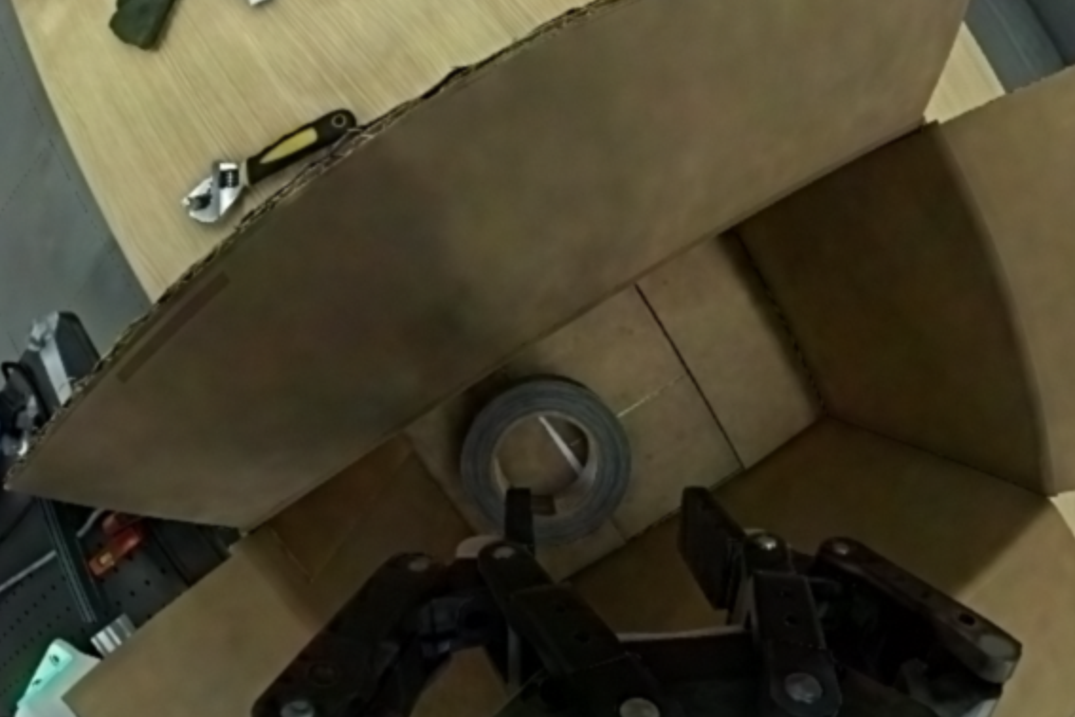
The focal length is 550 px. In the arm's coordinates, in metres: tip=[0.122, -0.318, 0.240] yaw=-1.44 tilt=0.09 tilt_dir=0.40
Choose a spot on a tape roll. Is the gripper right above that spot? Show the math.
Tape roll: pixel (592, 507)
Going straight down, the gripper lands at: (554, 401)
Gap right in the picture: about 0.030 m
Gap up in the picture: about -0.081 m
Picture right, in the arm's axes = (cos(yaw), sin(yaw)) = (cos(-1.44), sin(-1.44)) = (0.130, -0.991)
Picture up, in the arm's axes = (-sin(yaw), cos(yaw)) = (0.991, 0.130)
Move = gap right * picture right + gap up * picture up = 0.030 * (0.130, -0.991) + (-0.081) * (0.991, 0.130) = (-0.076, -0.040) m
New position = tip + move = (0.122, -0.318) + (-0.076, -0.040) = (0.046, -0.358) m
Length of the move = sqrt((-0.076)^2 + (-0.040)^2) = 0.086 m
Lined up (within 0.02 m)? 0.086 >= 0.02, so no
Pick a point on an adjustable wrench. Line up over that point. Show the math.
Adjustable wrench: pixel (226, 175)
Going straight down, the gripper lands at: (554, 401)
Gap right in the picture: about -0.273 m
Gap up in the picture: about 0.198 m
Picture right, in the arm's axes = (cos(yaw), sin(yaw)) = (cos(-1.44), sin(-1.44)) = (0.130, -0.991)
Picture up, in the arm's axes = (-sin(yaw), cos(yaw)) = (0.991, 0.130)
Move = gap right * picture right + gap up * picture up = -0.273 * (0.130, -0.991) + 0.198 * (0.991, 0.130) = (0.161, 0.296) m
New position = tip + move = (0.122, -0.318) + (0.161, 0.296) = (0.283, -0.022) m
Length of the move = sqrt(0.161^2 + 0.296^2) = 0.337 m
Lined up to begin with (within 0.02 m)? 0.337 >= 0.02, so no
